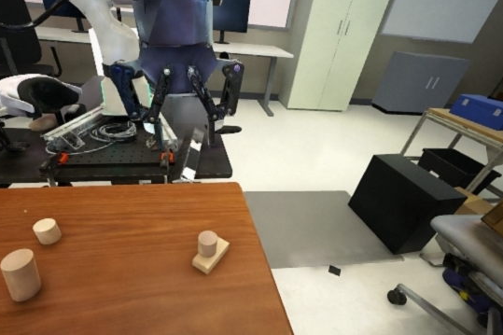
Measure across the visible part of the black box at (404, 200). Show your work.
True size ~ 47.2 cm
Opposite edges: (380, 239), (424, 169)
Apparent size = sqrt((424 - 380)**2 + (239 - 169)**2) = 83 px
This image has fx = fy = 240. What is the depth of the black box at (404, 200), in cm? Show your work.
Distance = focal length * true size / apparent size = 240 * 47.2 / 83 = 136.5 cm
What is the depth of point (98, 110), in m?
0.804
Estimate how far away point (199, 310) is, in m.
0.312
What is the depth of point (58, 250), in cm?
36.6
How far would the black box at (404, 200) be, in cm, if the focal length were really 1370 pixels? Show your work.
Distance = focal length * true size / apparent size = 1370 * 47.2 / 83 = 779.1 cm
